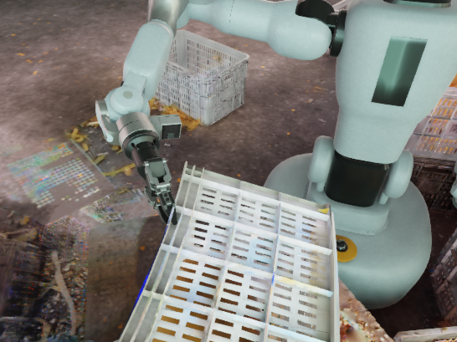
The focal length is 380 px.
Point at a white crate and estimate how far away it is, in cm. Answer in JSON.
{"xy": [193, 91], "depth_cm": 191.6}
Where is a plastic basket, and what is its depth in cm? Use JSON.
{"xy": [320, 288], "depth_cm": 55.6}
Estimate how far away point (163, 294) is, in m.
0.506
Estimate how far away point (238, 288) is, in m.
0.546
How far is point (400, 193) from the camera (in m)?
1.059
